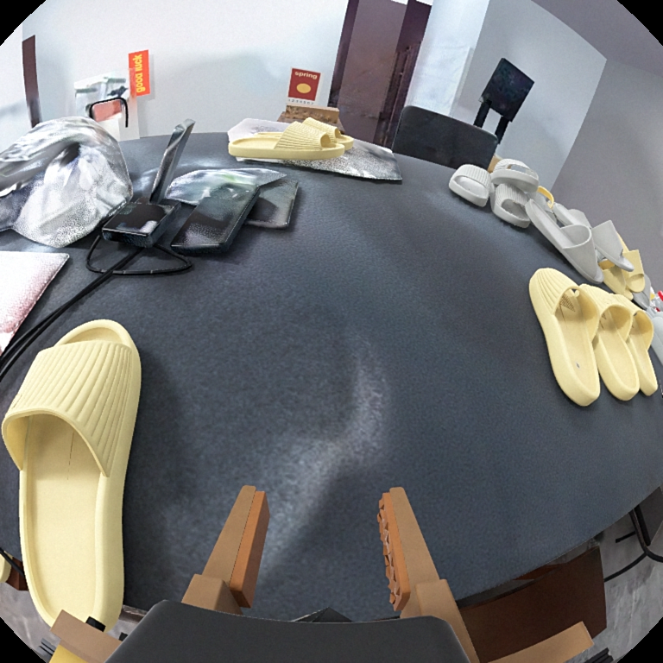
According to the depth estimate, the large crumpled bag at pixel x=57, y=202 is twenty-eight centimetres from the camera.
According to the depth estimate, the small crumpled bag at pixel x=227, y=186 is thirty-nine centimetres from the camera.
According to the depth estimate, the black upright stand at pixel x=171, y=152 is thirty-one centimetres from the camera.
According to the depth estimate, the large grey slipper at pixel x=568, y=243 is fifty-six centimetres from the camera.
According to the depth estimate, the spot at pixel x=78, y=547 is eleven centimetres from the camera.
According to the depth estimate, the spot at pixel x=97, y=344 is seventeen centimetres from the camera.
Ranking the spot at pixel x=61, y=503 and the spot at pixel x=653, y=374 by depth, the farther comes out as the spot at pixel x=653, y=374.
